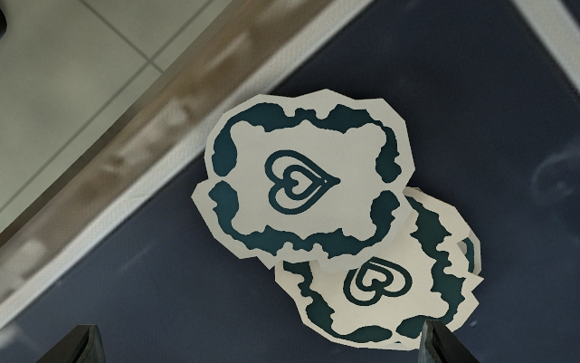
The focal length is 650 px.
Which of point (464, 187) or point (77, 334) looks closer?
point (77, 334)

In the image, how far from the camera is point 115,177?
18.0cm

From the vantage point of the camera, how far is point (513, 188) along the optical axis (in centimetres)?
18.2

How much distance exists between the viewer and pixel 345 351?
0.216 meters

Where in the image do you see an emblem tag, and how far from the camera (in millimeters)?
(323, 157), 171 millimeters

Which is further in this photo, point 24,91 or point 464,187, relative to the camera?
point 24,91

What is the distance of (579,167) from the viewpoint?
0.587ft

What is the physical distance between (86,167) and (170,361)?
7.6 centimetres

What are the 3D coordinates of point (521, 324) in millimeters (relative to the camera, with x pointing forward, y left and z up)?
(210, -74, -46)

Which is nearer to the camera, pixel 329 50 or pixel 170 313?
pixel 329 50

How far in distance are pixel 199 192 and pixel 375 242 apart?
0.050 m

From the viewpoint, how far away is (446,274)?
19.1cm

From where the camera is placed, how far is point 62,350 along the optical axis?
0.416 ft

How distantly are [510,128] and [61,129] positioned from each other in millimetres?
826

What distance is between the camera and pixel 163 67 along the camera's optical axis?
0.859m

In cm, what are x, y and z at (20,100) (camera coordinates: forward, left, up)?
(88.3, 36.4, 10.9)

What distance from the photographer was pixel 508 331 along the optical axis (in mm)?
211
